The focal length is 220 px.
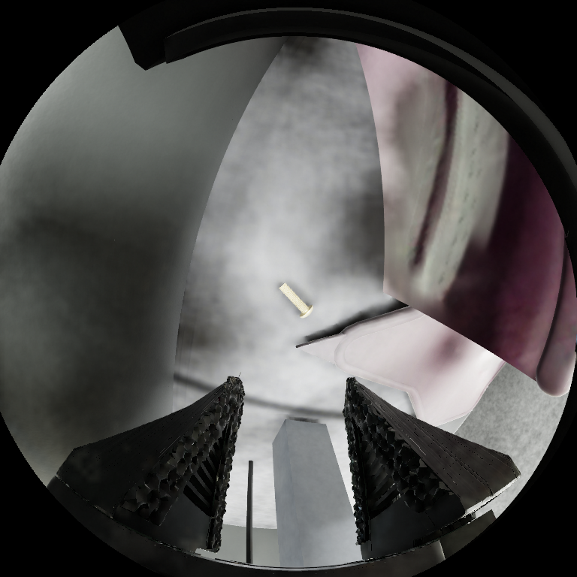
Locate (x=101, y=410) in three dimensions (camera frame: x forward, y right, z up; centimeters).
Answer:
(6.0, -8.4, -5.5)

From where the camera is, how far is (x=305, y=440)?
0.500ft

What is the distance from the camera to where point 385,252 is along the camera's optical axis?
0.150 metres

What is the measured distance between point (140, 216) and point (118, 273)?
23mm

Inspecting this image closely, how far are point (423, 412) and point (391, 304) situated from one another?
0.489ft

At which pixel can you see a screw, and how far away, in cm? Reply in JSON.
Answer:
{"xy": [300, 303], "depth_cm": 14.7}

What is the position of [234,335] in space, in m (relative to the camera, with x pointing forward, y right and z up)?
(0.158, -0.041, -0.036)

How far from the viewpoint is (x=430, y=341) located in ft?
0.503

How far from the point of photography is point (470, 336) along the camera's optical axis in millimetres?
79

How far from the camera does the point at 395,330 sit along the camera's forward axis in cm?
14.6

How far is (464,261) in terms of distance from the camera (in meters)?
0.081

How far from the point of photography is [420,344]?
0.153m

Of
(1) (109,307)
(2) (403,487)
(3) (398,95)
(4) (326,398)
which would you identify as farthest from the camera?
(4) (326,398)

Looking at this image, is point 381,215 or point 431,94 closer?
point 431,94

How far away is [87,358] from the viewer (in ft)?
0.173

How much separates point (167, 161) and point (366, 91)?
0.554 ft

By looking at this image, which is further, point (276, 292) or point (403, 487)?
point (276, 292)

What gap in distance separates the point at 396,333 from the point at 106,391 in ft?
0.601
